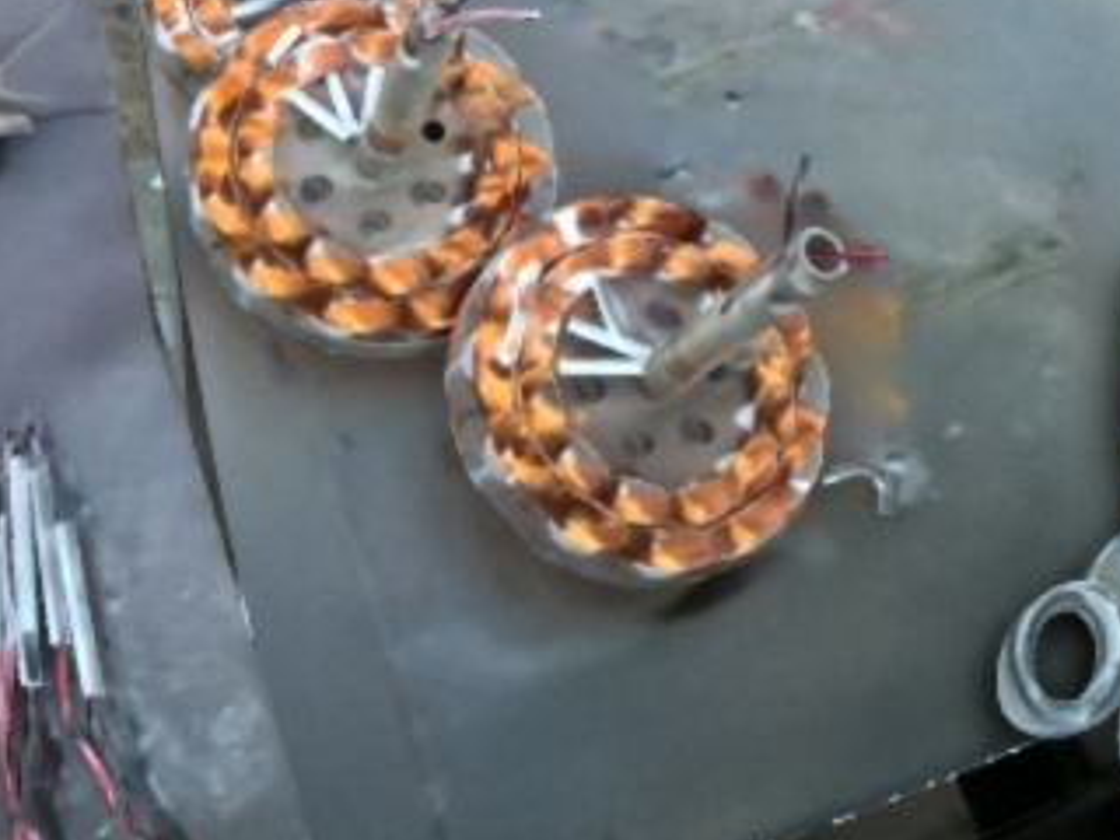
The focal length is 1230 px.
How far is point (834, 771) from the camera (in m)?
0.343
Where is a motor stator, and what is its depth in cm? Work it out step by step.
Pixel: (687, 470)
Edge pixels: (642, 199), (718, 573)
Size in the image = √((718 - 642)² + (573 - 199)²) = 382 px
Physical size ≈ 11.7 cm
Distance = focal length · physical size / size in the image = 1230 · 11.7 / 382 = 37.7 cm
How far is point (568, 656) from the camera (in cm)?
35.3
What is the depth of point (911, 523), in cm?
40.1
